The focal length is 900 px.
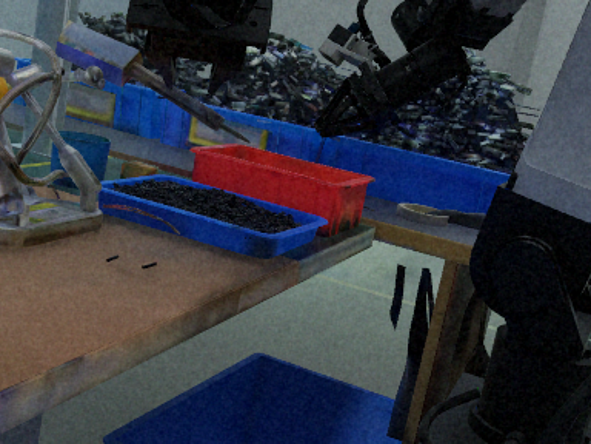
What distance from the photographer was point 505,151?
1.29 m

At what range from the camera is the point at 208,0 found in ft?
1.95

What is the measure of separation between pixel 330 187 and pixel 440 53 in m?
0.27

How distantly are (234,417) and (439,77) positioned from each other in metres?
0.86

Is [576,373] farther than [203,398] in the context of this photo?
No

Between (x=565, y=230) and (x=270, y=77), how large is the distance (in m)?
0.96

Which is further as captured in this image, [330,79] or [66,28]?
[330,79]

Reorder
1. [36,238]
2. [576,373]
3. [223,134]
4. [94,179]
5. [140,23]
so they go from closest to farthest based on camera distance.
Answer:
[576,373]
[140,23]
[36,238]
[94,179]
[223,134]

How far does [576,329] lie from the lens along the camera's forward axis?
18.70 inches

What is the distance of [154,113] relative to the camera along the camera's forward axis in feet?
4.70

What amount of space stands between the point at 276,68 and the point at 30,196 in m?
0.59

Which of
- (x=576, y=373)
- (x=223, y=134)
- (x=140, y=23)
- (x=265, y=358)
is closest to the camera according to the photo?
(x=576, y=373)

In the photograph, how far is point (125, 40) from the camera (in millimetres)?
1522

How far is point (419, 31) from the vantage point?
118.7cm

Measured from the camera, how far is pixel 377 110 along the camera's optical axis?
1.16m

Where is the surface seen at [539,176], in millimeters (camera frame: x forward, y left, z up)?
(484, -130, 24)

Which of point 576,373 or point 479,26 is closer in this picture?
point 576,373

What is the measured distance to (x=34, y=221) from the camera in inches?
30.47

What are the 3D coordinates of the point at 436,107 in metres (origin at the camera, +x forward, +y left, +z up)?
(1.335, -0.207, 0.169)

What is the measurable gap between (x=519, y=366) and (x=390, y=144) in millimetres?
860

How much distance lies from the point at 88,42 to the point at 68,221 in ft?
0.52

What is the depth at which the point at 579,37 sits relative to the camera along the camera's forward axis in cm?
47.8

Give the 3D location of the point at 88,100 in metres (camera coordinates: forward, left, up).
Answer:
(1.463, 0.340, 0.198)
